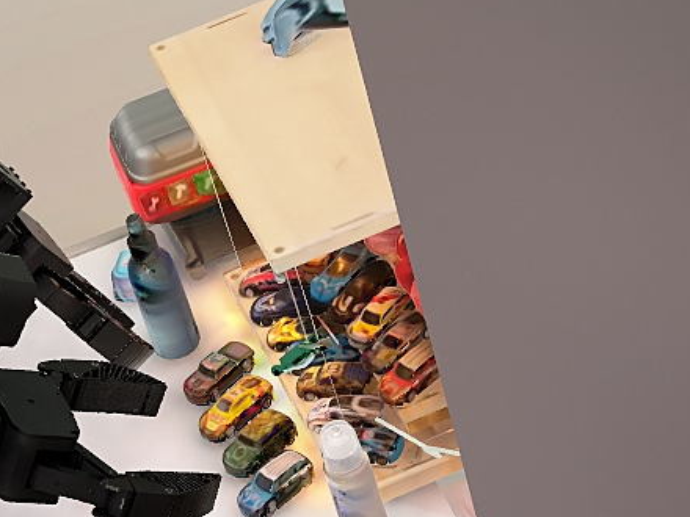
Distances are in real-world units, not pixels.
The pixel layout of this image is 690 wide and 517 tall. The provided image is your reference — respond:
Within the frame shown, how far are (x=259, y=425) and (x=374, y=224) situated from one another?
0.275m

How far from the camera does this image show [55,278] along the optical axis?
2655 millimetres

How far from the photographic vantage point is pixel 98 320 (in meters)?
2.658

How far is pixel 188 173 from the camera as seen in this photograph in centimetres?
282.0

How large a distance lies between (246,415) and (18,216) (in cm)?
24.9

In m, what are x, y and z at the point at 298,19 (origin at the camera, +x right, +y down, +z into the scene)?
(-0.036, -0.185, 2.664)

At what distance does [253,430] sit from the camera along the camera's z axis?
268.0cm

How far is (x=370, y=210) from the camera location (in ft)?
8.142

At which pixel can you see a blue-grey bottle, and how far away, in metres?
(170, 309), 2.781 metres

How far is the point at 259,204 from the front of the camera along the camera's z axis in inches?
99.22

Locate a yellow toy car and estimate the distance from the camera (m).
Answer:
(245,404), 2.720 m

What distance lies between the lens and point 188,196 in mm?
2810

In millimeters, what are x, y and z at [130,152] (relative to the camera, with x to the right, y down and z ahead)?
(-177, -87, 2835)

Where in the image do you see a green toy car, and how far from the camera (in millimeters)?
(267, 436), 2677 millimeters

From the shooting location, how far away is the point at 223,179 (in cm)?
255.7

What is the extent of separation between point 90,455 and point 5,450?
0.182 ft

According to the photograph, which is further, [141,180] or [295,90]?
[141,180]

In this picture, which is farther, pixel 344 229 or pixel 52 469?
pixel 344 229

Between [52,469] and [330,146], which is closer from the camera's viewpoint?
[52,469]

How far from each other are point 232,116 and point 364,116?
108mm
